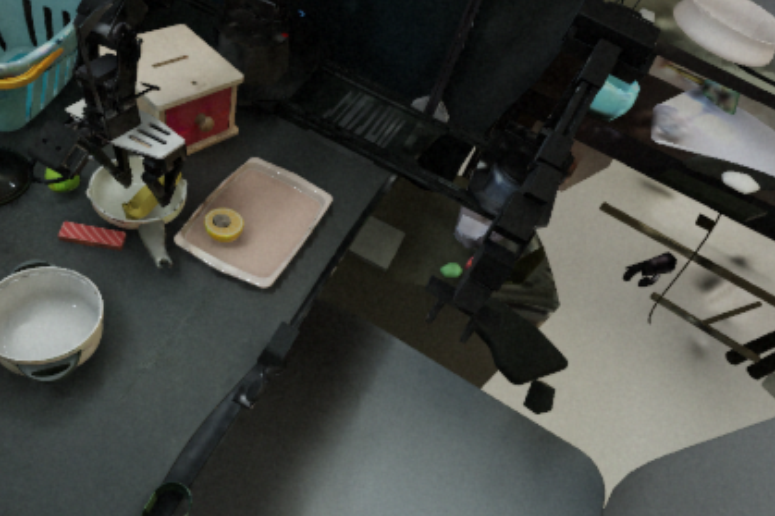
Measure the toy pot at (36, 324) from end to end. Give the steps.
Actual span: about 12.2 cm
Edge pixels: (3, 279), (84, 360)
Span in the image = sqrt((84 - 3)^2 + (360 - 279)^2) = 115 px
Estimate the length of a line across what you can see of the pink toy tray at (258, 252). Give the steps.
Actual span: about 15.2 cm
Edge pixels: (212, 192), (298, 249)
Span in the image = sqrt((298 - 212)^2 + (249 - 192)^2) = 103 px
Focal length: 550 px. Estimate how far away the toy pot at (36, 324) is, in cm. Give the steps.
Distance from the camera = focal length * actual span / span in the image = 550 * 12.2 / 115 = 58.3 cm
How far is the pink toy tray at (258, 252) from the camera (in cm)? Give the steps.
Distance from the camera = focal length * actual span / span in the image = 550 * 15.2 / 103 = 81.2 cm
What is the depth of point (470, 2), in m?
0.887
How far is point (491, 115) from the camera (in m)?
1.075
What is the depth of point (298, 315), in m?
0.730
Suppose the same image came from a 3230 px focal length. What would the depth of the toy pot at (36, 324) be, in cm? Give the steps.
Distance from the camera = focal length * actual span / span in the image = 3230 * 12.2 / 115 = 342.7 cm
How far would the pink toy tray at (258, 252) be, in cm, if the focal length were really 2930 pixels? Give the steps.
Distance from the camera = focal length * actual span / span in the image = 2930 * 15.2 / 103 = 432.4 cm
